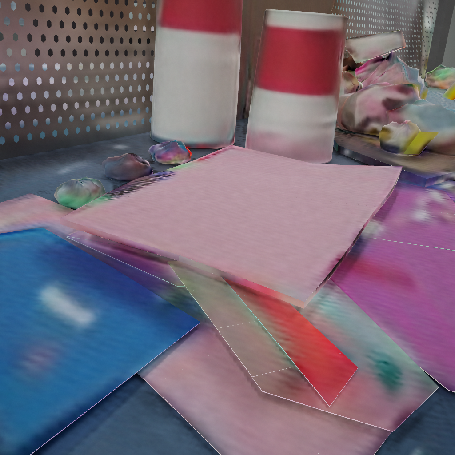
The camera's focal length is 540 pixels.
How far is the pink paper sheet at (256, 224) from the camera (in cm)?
24.7
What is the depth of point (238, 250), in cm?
22.1
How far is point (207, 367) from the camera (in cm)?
16.8
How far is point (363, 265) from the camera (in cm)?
24.8
